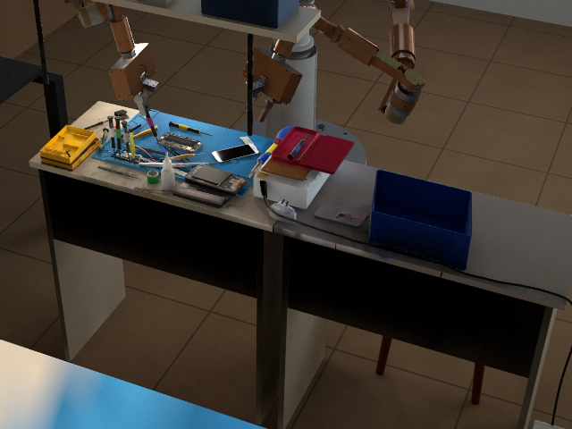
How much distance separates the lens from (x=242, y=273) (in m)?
2.657

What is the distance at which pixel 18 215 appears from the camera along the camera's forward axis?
149.28 inches

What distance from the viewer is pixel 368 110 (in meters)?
4.514

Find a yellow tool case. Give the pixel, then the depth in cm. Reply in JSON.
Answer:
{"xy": [75, 144], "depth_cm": 276.0}

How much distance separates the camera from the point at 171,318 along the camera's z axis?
334.3 centimetres

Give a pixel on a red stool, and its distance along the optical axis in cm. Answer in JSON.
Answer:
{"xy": [478, 374], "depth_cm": 299.4}

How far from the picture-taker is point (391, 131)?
4.366 meters

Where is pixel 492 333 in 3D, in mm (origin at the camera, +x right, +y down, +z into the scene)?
(507, 292, 2436)

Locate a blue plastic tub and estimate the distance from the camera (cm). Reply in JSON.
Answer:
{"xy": [429, 218], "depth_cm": 255.6}

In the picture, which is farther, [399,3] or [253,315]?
[253,315]

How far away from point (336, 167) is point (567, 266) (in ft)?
2.053

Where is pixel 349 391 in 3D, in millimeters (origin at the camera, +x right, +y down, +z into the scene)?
(196, 552, 3091)

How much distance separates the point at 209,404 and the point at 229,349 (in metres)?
0.245

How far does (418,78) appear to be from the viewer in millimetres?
2479

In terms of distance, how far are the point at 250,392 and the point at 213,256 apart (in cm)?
61.1

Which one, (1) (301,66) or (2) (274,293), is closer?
(2) (274,293)

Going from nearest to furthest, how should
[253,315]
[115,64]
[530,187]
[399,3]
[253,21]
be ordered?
1. [253,21]
2. [115,64]
3. [399,3]
4. [253,315]
5. [530,187]

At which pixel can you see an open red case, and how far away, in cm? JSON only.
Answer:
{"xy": [331, 158], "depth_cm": 260.5}

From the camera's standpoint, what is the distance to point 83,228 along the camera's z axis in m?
2.802

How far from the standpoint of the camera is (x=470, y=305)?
2414mm

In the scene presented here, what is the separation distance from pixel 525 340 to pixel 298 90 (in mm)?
1274
